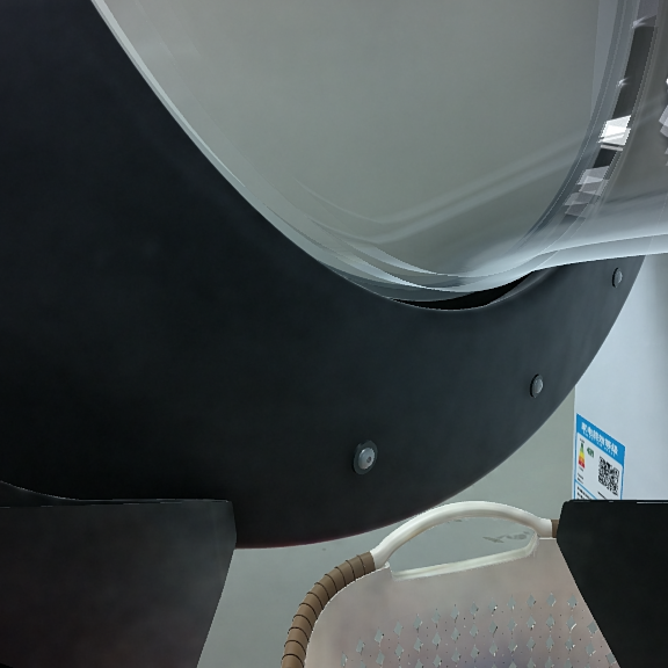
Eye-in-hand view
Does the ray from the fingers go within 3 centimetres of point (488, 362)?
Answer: No.
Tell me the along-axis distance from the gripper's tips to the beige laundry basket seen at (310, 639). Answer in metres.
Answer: 0.079 metres.
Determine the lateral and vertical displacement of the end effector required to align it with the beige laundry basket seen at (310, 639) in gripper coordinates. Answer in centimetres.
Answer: It's 3.2 centimetres to the left and 15.6 centimetres down.
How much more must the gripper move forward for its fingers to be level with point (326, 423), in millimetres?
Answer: That'd be 26 millimetres.
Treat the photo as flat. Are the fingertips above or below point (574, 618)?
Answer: The fingertips appear above point (574, 618) in the photo.
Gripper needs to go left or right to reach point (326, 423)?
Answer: Pretty sure it's left.
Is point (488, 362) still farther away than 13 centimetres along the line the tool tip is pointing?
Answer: No.
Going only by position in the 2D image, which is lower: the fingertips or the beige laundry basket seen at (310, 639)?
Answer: The beige laundry basket seen at (310, 639) is lower in the 2D image.
